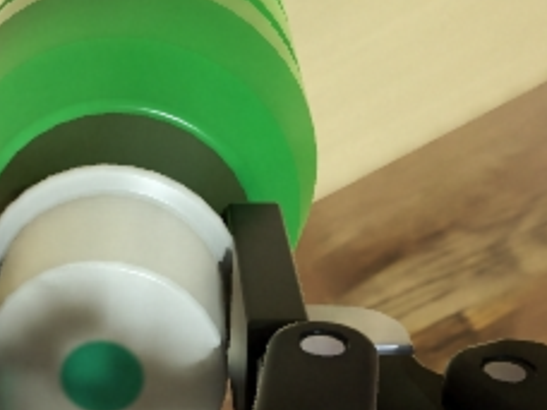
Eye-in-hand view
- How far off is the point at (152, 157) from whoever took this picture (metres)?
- The camera is 0.179 m from the point at (152, 157).
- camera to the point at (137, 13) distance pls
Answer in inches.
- Roughly 7.7 in.
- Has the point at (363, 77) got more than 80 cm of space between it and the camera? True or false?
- false
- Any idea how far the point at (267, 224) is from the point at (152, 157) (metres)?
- Looks like 0.018 m.
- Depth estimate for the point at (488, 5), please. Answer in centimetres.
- Somewhere near 39.3 cm.
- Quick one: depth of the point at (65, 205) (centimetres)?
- 16.7 cm or so.
